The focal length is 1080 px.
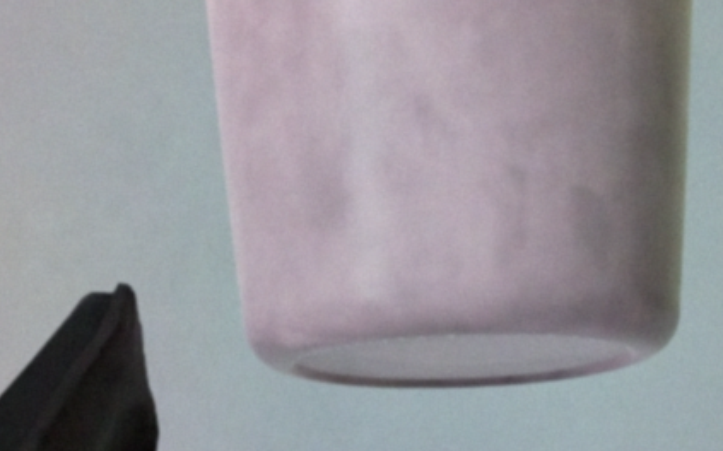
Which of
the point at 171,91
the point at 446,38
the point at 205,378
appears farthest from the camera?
the point at 171,91

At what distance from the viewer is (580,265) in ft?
0.388

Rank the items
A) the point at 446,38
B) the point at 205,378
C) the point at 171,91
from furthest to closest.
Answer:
the point at 171,91
the point at 205,378
the point at 446,38

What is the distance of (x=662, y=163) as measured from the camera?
0.128 meters

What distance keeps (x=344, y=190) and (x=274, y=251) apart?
13 mm

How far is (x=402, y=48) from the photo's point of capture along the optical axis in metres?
0.121

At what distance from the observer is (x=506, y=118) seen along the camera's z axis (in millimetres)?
119

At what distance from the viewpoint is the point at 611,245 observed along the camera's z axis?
0.120 meters

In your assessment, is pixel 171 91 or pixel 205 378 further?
pixel 171 91

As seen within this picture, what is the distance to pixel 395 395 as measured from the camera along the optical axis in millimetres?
583

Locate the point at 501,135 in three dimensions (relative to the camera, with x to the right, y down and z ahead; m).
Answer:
(0.015, -0.010, 0.118)

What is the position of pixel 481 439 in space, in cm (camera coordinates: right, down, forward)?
(6.5, 11.6, 57.6)

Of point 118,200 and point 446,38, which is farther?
point 118,200

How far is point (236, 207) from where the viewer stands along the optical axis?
0.451 feet

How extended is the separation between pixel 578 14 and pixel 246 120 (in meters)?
0.042

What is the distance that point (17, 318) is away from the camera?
59.4cm

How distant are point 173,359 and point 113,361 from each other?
47.4cm

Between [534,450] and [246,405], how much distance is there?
0.515 feet

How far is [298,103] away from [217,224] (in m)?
0.486

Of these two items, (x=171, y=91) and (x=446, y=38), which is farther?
(x=171, y=91)

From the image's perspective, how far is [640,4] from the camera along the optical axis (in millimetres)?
128

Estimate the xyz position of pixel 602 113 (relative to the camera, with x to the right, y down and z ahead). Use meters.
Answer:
(0.028, -0.013, 0.122)

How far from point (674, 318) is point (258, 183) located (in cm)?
5.4
